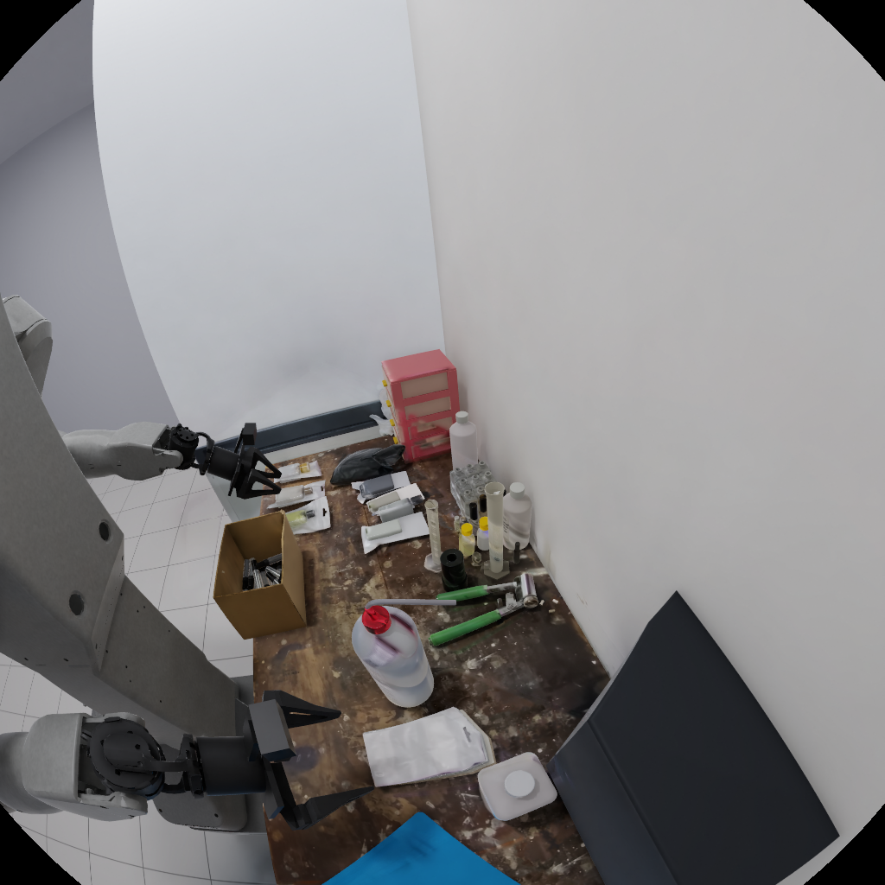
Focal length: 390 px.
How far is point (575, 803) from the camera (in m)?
0.298
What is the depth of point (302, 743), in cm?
43.8
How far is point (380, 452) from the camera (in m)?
0.924
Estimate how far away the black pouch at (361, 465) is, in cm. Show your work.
True span: about 17.4 cm
Opposite edges: (332, 473), (401, 455)
Apparent span = sqrt((401 - 332)^2 + (473 - 455)^2) = 71 px
Depth = focal length * true span / apparent span = 390 * 17.4 / 71 = 95.6 cm
